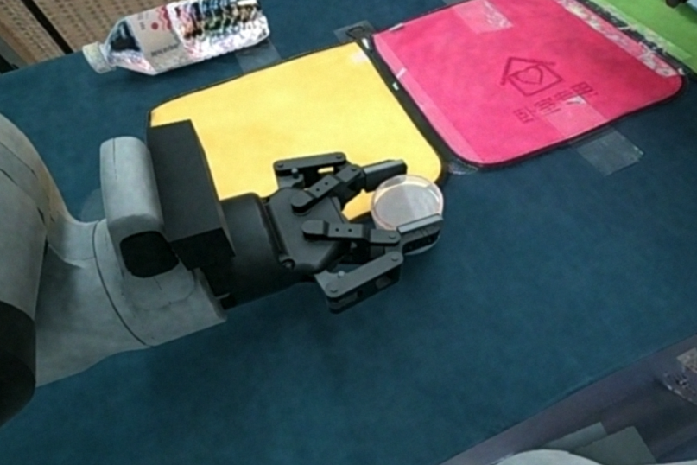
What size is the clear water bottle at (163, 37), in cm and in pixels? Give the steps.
Real size ≈ 21.3 cm
Edge pixels: (100, 56), (261, 9)
Size in the image = sqrt((261 - 100)^2 + (56 - 9)^2) = 168 px
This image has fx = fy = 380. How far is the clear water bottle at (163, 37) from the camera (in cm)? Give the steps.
Distance from the camera = focal length * real size / size in the image = 380 * 21.3 / 168 = 48.2 cm
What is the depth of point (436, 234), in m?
0.292
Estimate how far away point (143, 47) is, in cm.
48.2
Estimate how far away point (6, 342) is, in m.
0.130
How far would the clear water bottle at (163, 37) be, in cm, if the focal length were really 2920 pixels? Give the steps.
Distance from the camera = focal length * real size / size in the image = 2920 * 21.3 / 168 = 370.2 cm
